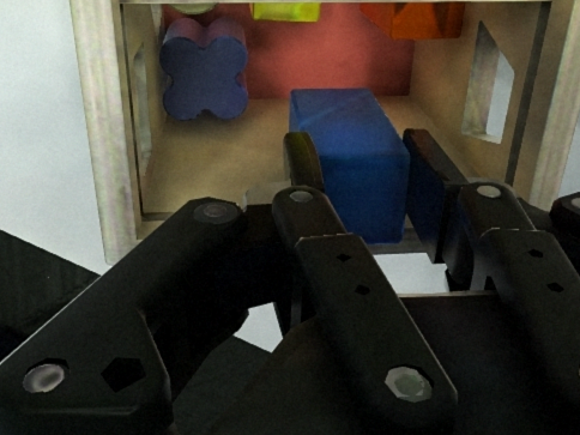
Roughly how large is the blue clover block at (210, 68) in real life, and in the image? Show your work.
True size ≈ 3.3 cm
Endpoints: (163, 70), (244, 67)
Size in pixels = sqrt((244 - 163)^2 + (70 - 67)^2) = 81 px
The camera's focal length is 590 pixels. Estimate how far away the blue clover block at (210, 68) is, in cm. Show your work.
Depth = focal length * true size / size in pixels = 590 * 3.3 / 81 = 24.0 cm
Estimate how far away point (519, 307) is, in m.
0.09
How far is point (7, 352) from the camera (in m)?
1.19
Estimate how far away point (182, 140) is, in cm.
24.3
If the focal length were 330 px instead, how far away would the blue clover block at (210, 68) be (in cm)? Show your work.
Depth = focal length * true size / size in pixels = 330 * 3.3 / 81 = 13.4 cm
